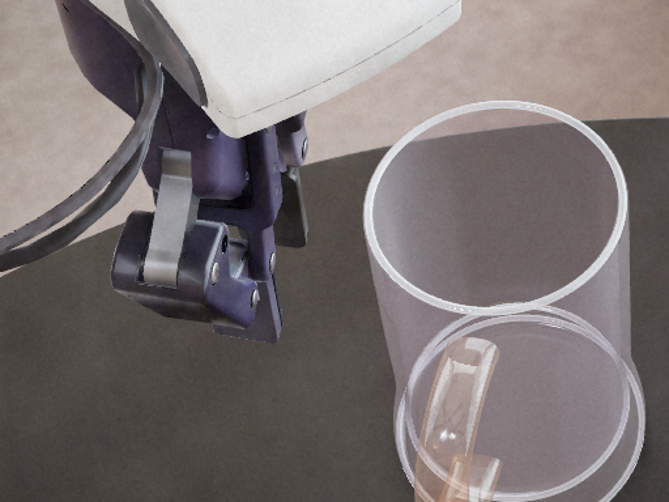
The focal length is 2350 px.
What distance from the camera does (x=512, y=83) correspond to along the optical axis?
1926 millimetres

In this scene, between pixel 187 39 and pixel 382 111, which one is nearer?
pixel 187 39

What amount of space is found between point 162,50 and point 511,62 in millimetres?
1412

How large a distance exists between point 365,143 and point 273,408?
3.288 feet

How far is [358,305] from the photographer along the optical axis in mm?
943

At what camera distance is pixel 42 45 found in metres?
2.011

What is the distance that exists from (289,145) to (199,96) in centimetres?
16.5

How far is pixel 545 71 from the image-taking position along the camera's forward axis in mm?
1928

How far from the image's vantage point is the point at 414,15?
52.9 centimetres

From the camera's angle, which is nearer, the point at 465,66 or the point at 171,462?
the point at 171,462

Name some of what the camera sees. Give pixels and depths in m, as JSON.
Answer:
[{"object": "clear cup", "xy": [518, 188], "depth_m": 0.840}]

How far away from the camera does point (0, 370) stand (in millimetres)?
946

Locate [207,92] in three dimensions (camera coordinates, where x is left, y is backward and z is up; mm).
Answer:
(29, -528, 36)

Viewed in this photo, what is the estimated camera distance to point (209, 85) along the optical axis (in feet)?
1.708

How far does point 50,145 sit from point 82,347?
1.019 metres

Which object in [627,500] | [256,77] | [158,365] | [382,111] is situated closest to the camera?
[256,77]

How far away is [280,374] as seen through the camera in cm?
93.0

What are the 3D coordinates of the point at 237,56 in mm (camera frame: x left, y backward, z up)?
(22, -520, 43)
